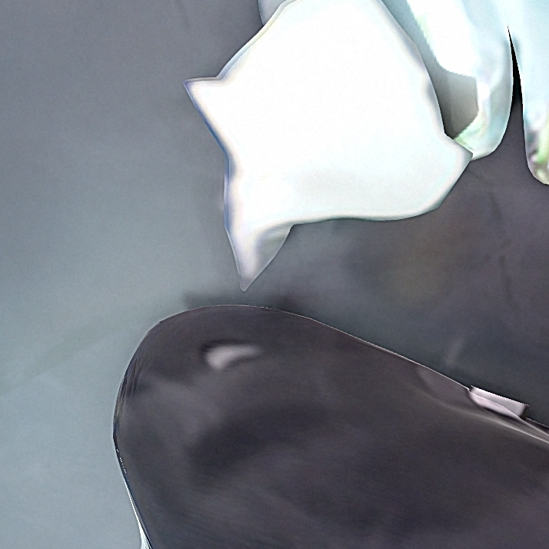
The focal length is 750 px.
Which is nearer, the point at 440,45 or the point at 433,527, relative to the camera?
the point at 433,527

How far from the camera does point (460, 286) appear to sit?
22.0 cm

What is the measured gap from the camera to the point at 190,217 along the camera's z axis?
233mm

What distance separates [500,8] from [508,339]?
93 mm

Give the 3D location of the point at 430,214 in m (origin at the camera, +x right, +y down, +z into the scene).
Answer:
(0.044, -0.017, 0.215)

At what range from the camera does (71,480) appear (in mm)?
276

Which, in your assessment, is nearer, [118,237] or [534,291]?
[534,291]

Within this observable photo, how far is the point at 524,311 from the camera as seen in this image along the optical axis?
218 millimetres

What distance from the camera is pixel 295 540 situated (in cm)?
16.5

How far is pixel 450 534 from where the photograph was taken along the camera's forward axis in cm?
15.9

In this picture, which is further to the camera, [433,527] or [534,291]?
[534,291]

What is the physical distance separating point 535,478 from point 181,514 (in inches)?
3.31

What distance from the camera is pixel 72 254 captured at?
24.6cm

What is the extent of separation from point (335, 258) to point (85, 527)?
0.473 feet

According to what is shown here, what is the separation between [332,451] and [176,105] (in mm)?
109

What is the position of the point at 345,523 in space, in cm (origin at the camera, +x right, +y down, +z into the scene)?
(1.6, 5.4, 16.7)

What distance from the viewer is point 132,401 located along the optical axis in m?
0.214
